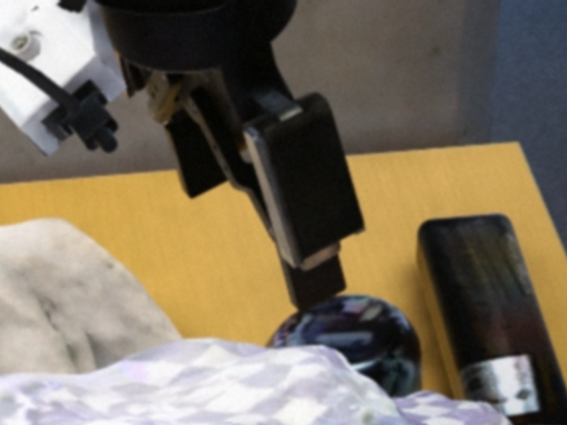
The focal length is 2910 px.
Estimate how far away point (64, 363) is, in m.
1.192
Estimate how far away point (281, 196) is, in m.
1.072
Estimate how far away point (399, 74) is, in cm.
140.1
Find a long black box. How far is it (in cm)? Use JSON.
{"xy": [502, 350], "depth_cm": 124.8}
